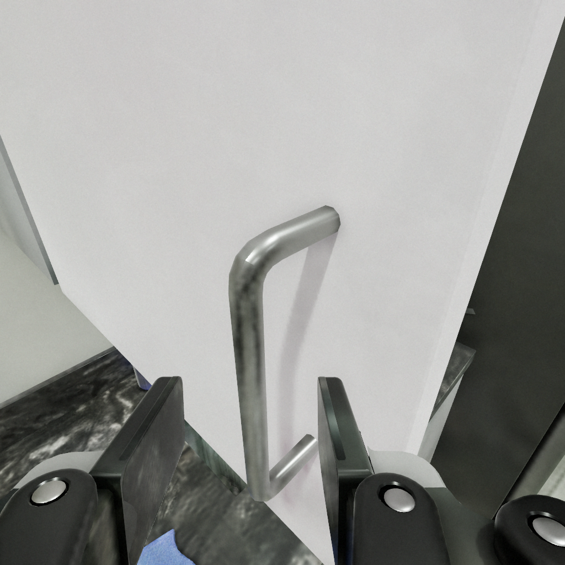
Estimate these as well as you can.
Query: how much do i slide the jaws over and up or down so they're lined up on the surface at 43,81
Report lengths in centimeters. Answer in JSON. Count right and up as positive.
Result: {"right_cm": -12.2, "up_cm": 12.1}
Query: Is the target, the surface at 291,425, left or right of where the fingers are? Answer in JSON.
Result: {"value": "right"}
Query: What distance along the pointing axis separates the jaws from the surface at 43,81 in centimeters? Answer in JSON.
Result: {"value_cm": 12.6}
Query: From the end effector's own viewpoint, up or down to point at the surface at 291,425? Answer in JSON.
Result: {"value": "down"}
